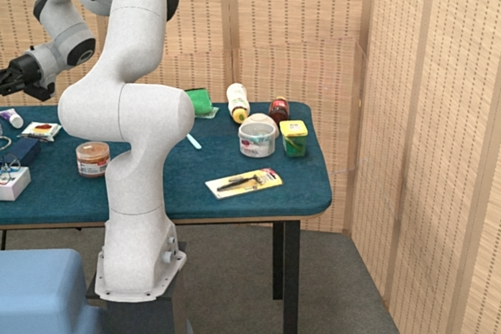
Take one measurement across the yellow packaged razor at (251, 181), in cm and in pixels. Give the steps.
Actual size: about 18.7 cm
Endpoints: (210, 191), (278, 176)
Apparent size = sqrt((278 - 210)^2 + (191 - 176)^2) = 70 px
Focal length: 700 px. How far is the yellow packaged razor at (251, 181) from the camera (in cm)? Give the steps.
Distance from the camera = focal length * actual size / apparent size = 700 * 18.7 / 70 = 187.0 cm
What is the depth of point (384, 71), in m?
2.415
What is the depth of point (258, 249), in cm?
288.9
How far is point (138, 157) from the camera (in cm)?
132.2
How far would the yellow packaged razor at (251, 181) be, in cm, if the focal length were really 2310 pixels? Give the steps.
Distance from the camera = focal length * actual size / apparent size = 2310 * 18.7 / 70 = 617.1 cm
